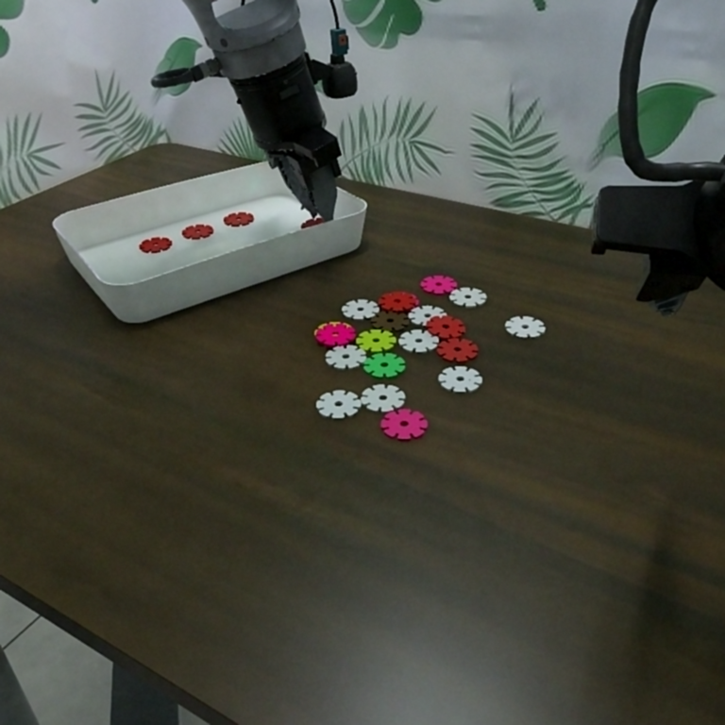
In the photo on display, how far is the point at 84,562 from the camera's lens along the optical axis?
1.441 ft

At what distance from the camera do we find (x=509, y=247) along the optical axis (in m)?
0.747

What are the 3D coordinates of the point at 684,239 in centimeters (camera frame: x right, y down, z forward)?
(13.1, -5.0, 31.2)

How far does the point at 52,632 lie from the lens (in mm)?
1273

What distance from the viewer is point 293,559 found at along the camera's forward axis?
43.6cm

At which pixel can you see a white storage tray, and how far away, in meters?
(188, 281), 0.652 meters

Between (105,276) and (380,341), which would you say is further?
(105,276)

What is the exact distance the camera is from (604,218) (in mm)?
319

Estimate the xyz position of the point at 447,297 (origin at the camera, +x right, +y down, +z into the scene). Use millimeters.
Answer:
(75, -57, 671)

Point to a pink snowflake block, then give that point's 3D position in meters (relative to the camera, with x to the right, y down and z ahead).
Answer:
[417,422], at (0.038, 0.041, 0.529)

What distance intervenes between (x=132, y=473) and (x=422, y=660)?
0.228 metres

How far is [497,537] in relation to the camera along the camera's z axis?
445mm

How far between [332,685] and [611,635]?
14.3 centimetres

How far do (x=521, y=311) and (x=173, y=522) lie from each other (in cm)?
34.0

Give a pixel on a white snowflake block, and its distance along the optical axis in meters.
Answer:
(534, 327), 0.624 meters

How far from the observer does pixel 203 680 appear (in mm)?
376

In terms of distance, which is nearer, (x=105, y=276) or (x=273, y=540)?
(x=273, y=540)

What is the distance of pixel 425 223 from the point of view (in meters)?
0.798

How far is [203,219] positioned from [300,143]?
20.3 cm
